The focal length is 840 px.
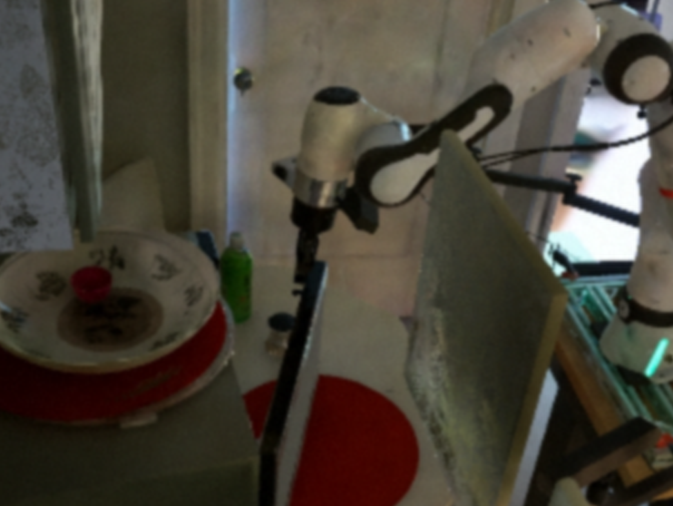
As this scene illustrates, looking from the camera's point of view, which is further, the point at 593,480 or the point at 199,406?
the point at 199,406

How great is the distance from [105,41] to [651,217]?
139.6 cm

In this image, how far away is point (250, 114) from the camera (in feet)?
8.22

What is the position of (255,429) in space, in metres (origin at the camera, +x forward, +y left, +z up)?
(1.546, 0.147, -0.321)

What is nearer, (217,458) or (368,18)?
(217,458)

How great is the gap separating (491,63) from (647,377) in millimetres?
700

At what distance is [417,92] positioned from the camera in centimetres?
253.1

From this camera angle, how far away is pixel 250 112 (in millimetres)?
2502

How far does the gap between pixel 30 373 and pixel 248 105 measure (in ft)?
4.74

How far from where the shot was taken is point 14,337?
3.924ft

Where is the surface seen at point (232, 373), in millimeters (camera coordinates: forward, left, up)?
(1227, 149, -174)

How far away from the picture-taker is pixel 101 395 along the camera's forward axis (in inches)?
45.49

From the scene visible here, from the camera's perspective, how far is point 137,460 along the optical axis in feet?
3.56

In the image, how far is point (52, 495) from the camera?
3.394 feet

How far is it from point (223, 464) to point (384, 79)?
163.7 cm

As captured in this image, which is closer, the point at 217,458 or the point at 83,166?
the point at 83,166

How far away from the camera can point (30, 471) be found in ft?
3.48
